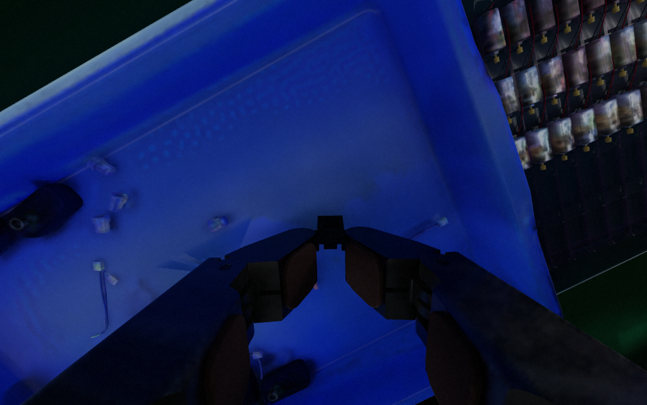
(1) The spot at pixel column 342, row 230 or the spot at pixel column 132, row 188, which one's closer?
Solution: The spot at pixel column 342, row 230.
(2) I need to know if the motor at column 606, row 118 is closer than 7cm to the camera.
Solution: No.
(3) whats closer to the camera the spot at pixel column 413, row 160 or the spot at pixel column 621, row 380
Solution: The spot at pixel column 621, row 380.
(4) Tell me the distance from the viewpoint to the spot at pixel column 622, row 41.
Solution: Roughly 14.0cm.
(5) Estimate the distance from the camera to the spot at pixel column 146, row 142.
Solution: Roughly 15.8cm.
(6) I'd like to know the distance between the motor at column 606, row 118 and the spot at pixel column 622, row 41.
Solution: Roughly 4.7cm.
